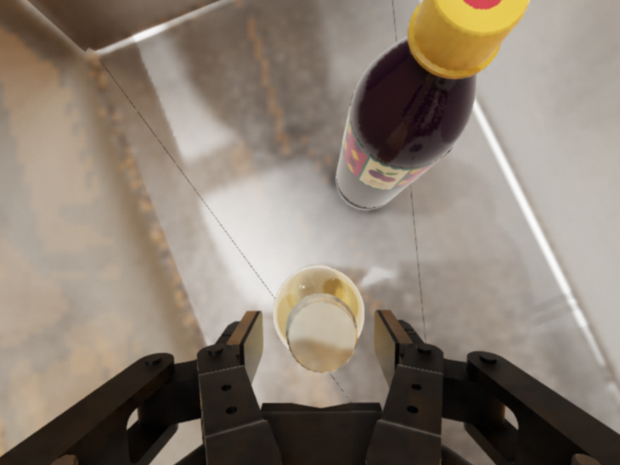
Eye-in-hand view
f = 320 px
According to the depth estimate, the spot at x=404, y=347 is 11.4 cm from the camera.
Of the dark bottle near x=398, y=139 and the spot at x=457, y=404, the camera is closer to the spot at x=457, y=404.
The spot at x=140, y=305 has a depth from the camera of 25.5 cm.
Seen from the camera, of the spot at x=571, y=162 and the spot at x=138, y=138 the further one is the spot at x=138, y=138.
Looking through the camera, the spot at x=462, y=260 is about 32.1 cm away.
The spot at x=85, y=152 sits 27.0 cm from the camera.
